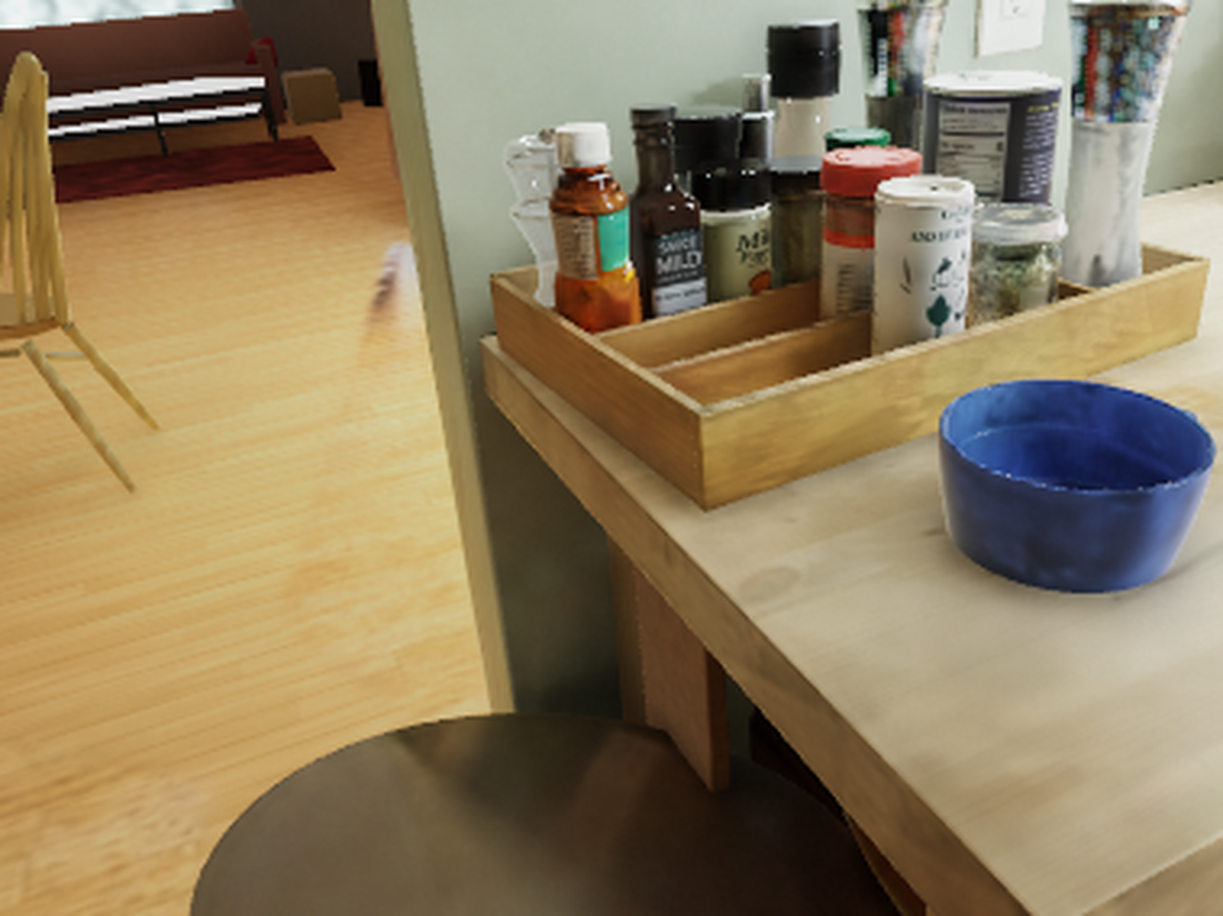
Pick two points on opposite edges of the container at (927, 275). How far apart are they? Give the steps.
Physical size ≈ 4.7 cm
Opposite edges: (875, 266), (967, 268)
Apparent size = sqrt((967 - 875)^2 + (268 - 266)^2) = 92 px
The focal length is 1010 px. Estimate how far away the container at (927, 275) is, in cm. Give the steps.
Distance = focal length * physical size / apparent size = 1010 * 4.7 / 92 = 51.6 cm
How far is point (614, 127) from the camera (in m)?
0.696
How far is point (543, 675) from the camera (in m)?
0.853
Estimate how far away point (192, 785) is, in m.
1.604
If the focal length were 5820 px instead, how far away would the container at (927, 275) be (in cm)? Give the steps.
Distance = focal length * physical size / apparent size = 5820 * 4.7 / 92 = 297.3 cm
